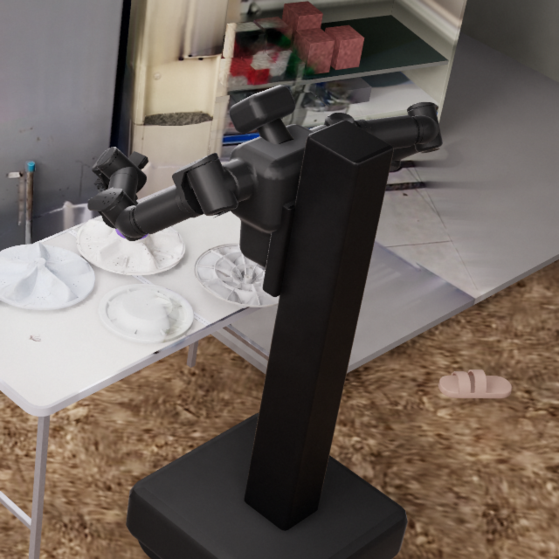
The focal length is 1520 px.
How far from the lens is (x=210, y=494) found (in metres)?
4.269

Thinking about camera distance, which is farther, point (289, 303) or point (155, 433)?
point (155, 433)

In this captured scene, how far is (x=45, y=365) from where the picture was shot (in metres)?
3.935

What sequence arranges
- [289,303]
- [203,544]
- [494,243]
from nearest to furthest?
1. [289,303]
2. [203,544]
3. [494,243]

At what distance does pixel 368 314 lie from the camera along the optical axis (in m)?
5.487

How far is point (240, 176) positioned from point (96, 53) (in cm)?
131.3

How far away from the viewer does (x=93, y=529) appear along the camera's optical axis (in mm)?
4453

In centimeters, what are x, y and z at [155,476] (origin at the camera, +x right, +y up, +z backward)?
(-35.1, -55.6, -430.1)

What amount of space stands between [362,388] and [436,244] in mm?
966

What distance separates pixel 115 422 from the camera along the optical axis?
486.1 centimetres

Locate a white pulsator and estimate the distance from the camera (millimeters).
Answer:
(61, 286), 4160 millimeters

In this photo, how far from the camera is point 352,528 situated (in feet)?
13.903

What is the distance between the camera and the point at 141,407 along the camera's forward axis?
4.939 meters

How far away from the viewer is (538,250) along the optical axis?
6.019m

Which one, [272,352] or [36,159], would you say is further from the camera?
[36,159]

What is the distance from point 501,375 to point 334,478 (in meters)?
1.171

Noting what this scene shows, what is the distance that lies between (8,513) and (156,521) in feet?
1.706

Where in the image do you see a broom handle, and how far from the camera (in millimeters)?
[29,168], 4894 millimeters

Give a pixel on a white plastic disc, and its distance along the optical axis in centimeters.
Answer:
(154, 307), 415.1 centimeters

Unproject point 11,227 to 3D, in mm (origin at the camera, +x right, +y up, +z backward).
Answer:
(-892, 173, -5077)
